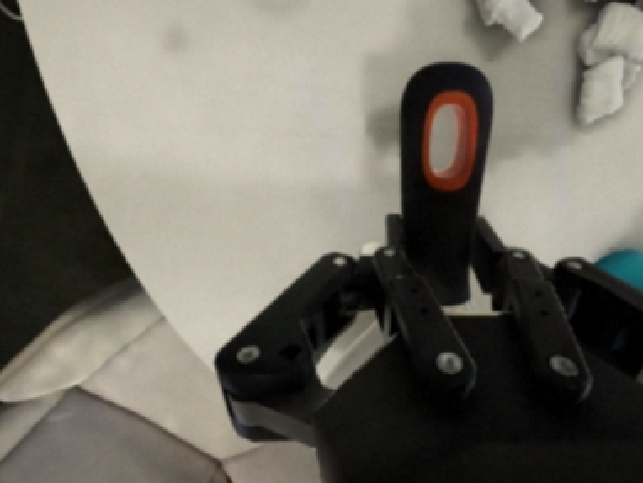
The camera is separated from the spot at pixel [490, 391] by 0.07 m.
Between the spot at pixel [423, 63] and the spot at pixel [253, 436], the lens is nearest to the spot at pixel [253, 436].
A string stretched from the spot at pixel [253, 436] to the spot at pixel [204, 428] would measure 0.89 m.
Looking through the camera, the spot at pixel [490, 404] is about 0.07 m away.
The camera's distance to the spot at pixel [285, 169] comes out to 0.21 m.
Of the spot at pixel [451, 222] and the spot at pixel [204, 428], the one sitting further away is the spot at pixel [204, 428].
